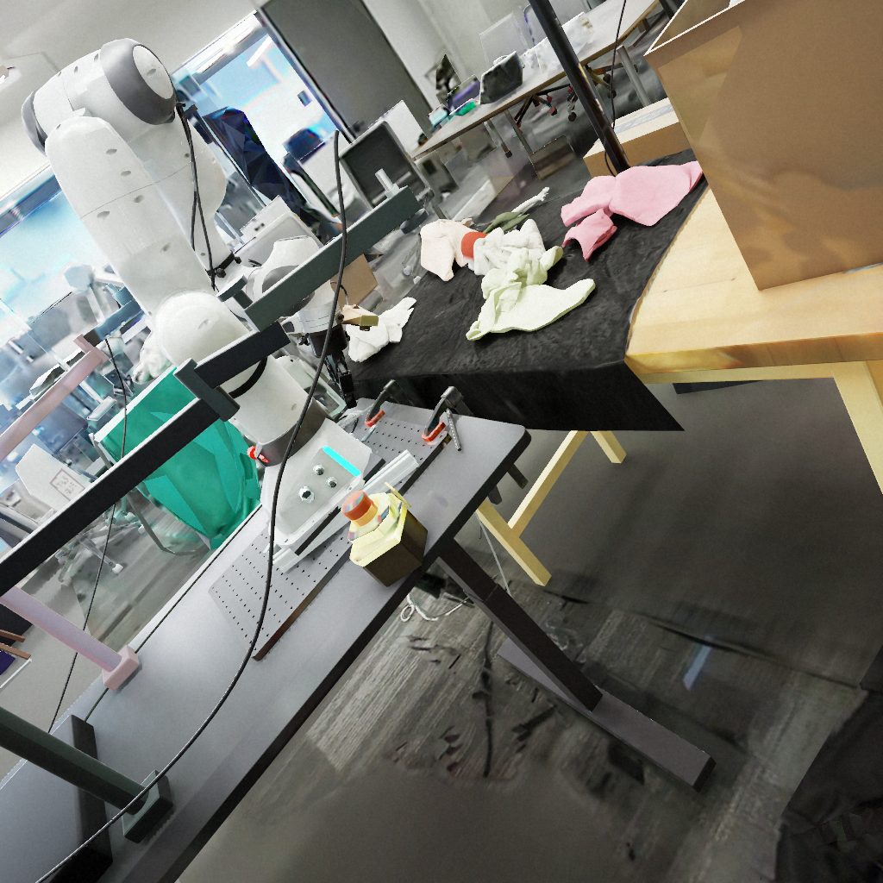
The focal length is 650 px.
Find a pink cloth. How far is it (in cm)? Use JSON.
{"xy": [648, 196], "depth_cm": 114.3}
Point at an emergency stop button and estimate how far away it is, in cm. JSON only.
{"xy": [371, 530], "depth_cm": 86.0}
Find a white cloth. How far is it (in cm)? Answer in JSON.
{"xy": [385, 332], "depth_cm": 146.8}
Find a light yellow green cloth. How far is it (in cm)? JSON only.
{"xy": [508, 303], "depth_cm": 116.7}
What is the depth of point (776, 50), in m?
0.611
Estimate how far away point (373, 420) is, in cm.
127.0
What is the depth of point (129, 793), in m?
0.817
